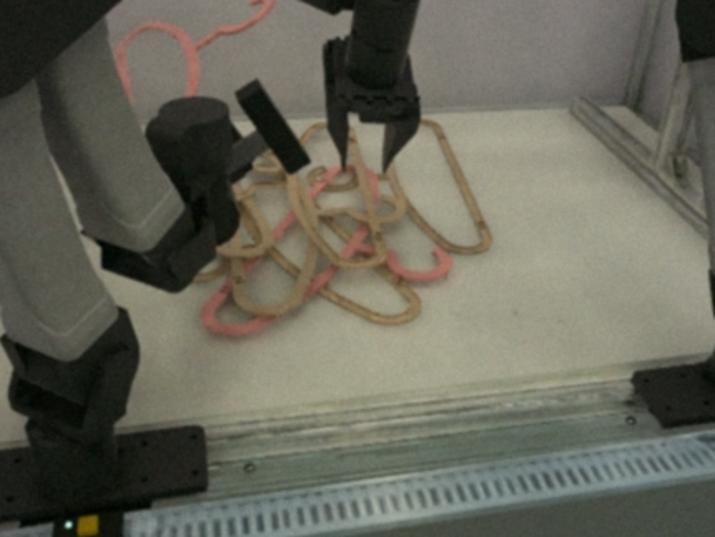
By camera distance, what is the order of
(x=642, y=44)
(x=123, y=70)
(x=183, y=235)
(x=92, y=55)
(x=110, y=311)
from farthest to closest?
1. (x=642, y=44)
2. (x=123, y=70)
3. (x=183, y=235)
4. (x=110, y=311)
5. (x=92, y=55)

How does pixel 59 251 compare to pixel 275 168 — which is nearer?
pixel 59 251

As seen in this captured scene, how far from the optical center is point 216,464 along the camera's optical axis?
680mm

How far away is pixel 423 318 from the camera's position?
33.42 inches

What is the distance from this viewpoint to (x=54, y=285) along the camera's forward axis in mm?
514

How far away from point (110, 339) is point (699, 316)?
63.8cm

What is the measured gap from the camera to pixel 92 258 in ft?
3.05

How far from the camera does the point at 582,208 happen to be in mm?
1075

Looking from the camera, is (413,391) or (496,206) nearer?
(413,391)

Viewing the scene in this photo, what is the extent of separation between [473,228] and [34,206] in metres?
0.64

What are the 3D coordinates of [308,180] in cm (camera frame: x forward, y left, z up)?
(110.9, 7.0, 12.6)

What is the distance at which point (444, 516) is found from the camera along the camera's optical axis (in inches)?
24.35

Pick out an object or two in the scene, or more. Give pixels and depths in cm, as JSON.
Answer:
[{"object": "pink hanger", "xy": [215, 325], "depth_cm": 81.1}, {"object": "beige hanger", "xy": [315, 233], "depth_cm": 95.5}]

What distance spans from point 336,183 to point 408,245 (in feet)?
0.62

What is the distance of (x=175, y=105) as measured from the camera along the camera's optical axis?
2.102ft

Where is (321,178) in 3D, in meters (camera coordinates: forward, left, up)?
(1.104, 0.051, 0.128)

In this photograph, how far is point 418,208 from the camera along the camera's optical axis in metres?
1.06

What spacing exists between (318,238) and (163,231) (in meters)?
0.37
